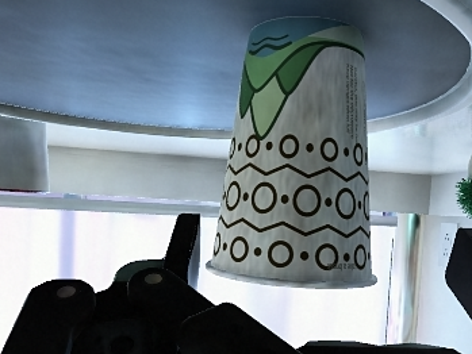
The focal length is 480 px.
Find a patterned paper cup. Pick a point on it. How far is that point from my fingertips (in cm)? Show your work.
Where the fingertips would meet: pixel (320, 229), depth: about 17.3 cm
Patterned paper cup: pixel (322, 203), depth: about 21.4 cm
Forward = object depth - fingertip depth = 21.4 - 17.3 = 4.1 cm
Right of the fingertips: about 0.6 cm
Down from the fingertips: about -1.2 cm
Straight-line distance = sqrt(forward^2 + right^2 + down^2) = sqrt(4.1^2 + 0.6^2 + (-1.2)^2) = 4.3 cm
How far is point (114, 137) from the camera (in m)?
0.864
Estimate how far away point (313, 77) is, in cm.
21.6
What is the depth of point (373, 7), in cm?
20.4
